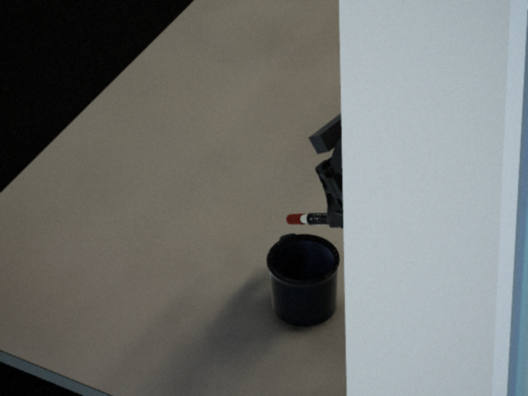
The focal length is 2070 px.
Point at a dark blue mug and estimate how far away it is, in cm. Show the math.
Location: (304, 274)
Edge pixels: (299, 326), (304, 234)
Apparent span = √((304 − 299)² + (326 − 234)²) = 92 px
True span ≈ 13.3 cm
Depth = focal length × true span ÷ apparent span = 2070 × 13.3 ÷ 92 = 299.2 cm
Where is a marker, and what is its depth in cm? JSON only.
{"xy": [308, 219], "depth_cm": 287.5}
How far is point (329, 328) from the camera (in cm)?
297.1
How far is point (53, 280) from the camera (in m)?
3.071
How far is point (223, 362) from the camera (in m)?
2.928
